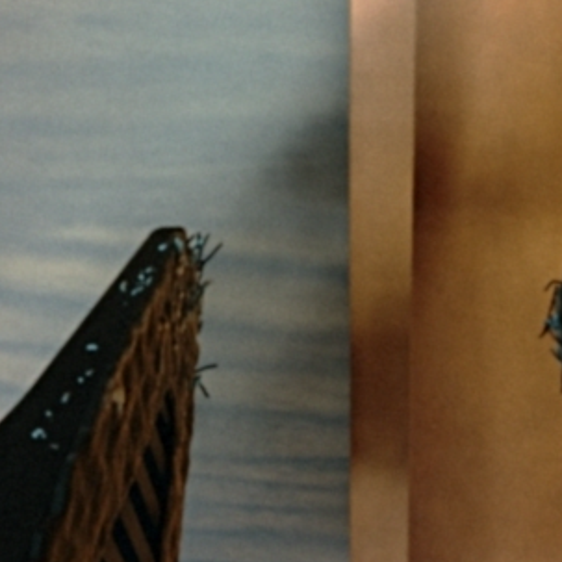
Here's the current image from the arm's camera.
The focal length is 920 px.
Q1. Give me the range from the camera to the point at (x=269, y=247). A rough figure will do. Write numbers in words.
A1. Six inches.

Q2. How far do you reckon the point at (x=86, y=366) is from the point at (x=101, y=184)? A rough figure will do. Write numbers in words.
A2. Three inches.

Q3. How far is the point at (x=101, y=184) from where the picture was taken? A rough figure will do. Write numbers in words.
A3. Six inches.

